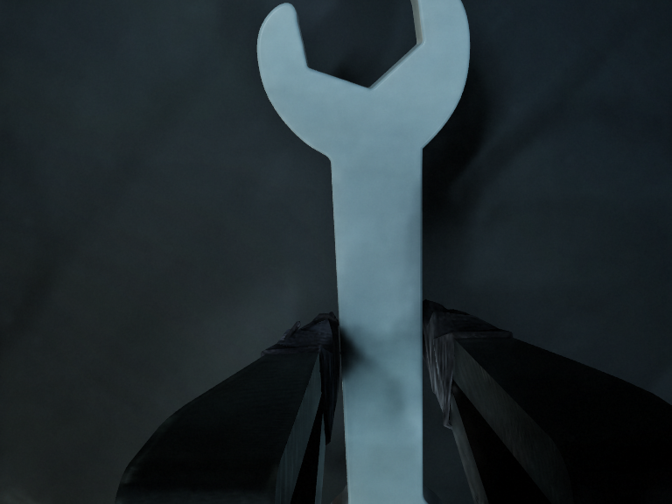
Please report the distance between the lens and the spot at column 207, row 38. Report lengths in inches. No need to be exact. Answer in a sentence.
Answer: The spot at column 207, row 38 has a depth from the camera of 6 in.
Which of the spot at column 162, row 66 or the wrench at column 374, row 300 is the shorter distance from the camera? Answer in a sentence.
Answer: Of the spot at column 162, row 66 and the wrench at column 374, row 300, nearest the camera position is the wrench at column 374, row 300.
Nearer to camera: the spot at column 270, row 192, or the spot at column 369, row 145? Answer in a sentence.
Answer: Of the spot at column 270, row 192 and the spot at column 369, row 145, nearest the camera position is the spot at column 369, row 145.
